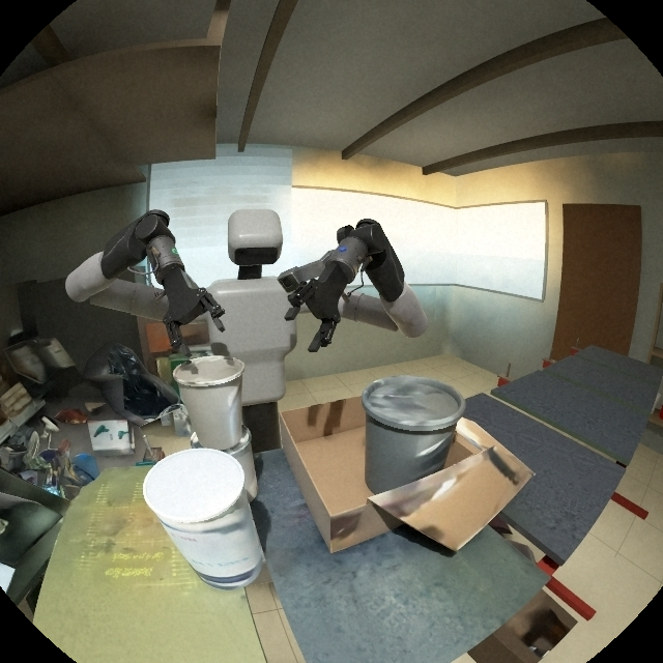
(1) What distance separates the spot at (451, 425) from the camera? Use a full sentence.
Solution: The picture puts the spot at (451, 425) at a depth of 425 mm.
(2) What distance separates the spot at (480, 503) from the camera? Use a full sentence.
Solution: The picture puts the spot at (480, 503) at a depth of 381 mm.
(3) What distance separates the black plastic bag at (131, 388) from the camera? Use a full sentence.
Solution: The picture puts the black plastic bag at (131, 388) at a depth of 1443 mm.
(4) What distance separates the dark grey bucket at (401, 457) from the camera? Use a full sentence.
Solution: The picture puts the dark grey bucket at (401, 457) at a depth of 450 mm.
